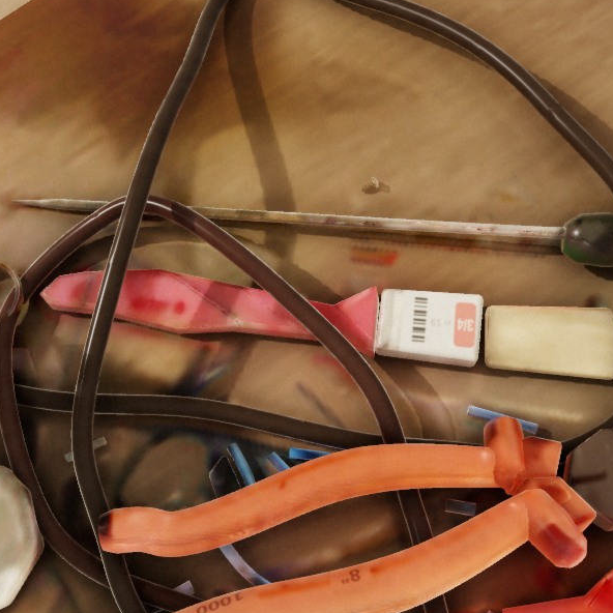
The range from the camera to the black power cord seen at (80, 400) is 253 mm.
The spot at pixel (36, 284) is at a depth of 291 mm.
Looking through the camera, the paintbrush seen at (451, 314) is about 275 mm away.
